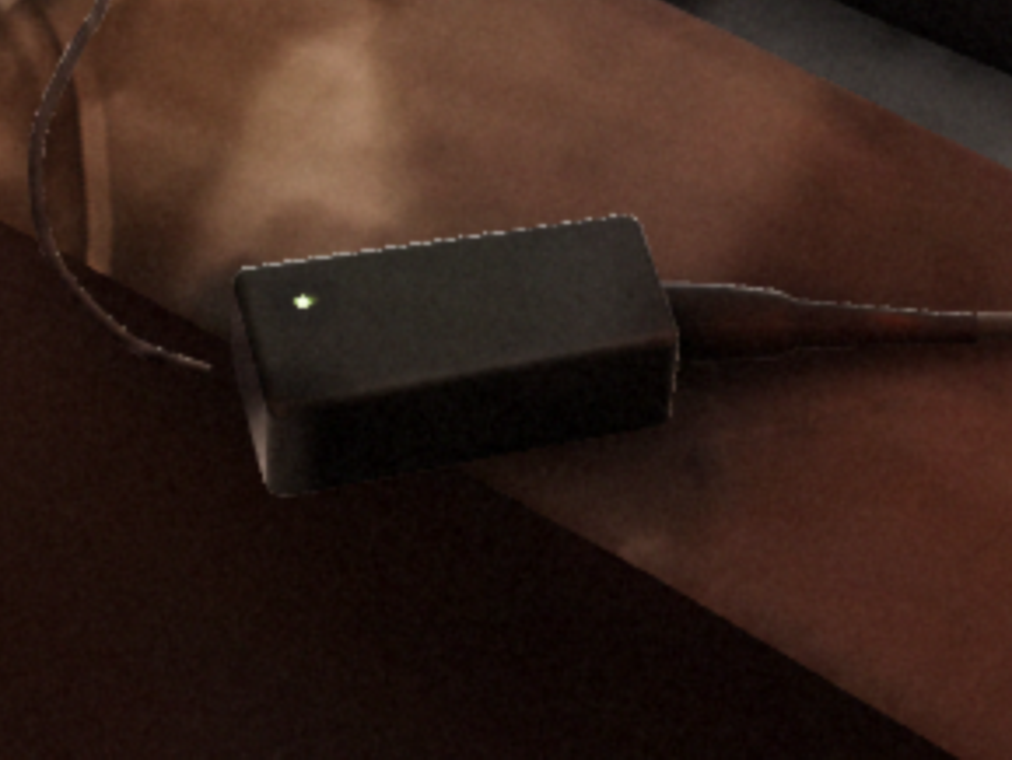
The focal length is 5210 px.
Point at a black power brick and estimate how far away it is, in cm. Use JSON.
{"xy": [320, 365], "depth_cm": 114.1}
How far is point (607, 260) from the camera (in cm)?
116.0
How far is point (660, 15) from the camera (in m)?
1.250
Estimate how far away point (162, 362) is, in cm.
115.2
